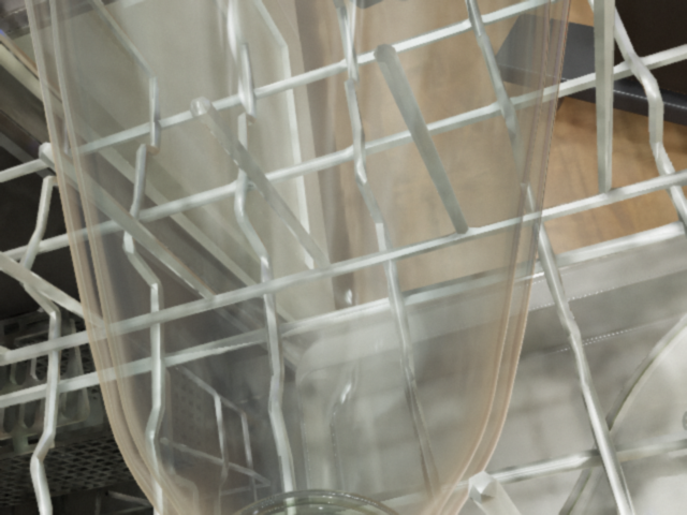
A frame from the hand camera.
The distance from the camera to the dishwasher rack at (623, 465) is 21 centimetres.
Along the camera's viewing axis, point (664, 430) is 21 centimetres out.
The camera is separated from point (604, 250) by 22 centimetres.
From the camera, point (683, 161) is more distant than point (623, 248) by 63 centimetres.
